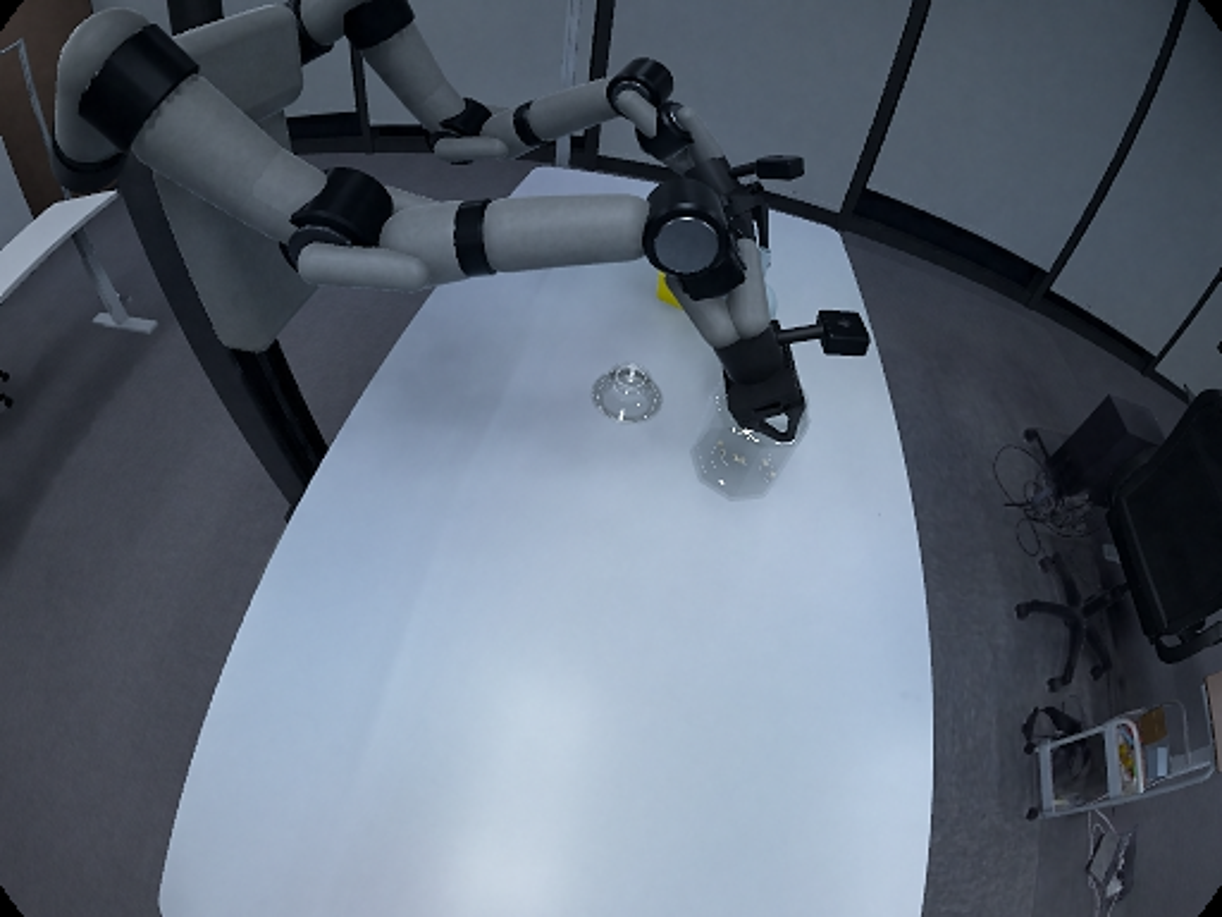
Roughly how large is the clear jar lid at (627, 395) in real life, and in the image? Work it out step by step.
Physical span: about 8.2 cm
Opposite edges: (601, 414), (653, 377)
Apparent span = sqrt((653 - 601)^2 + (414 - 377)^2) = 64 px
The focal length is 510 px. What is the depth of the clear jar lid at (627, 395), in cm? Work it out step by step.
Distance from the camera = focal length * physical span / apparent span = 510 * 8.2 / 64 = 65.3 cm
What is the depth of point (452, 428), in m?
0.64
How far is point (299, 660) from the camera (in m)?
0.44
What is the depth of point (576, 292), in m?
0.84
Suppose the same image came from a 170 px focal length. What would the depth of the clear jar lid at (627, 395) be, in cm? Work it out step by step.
Distance from the camera = focal length * physical span / apparent span = 170 * 8.2 / 64 = 21.8 cm
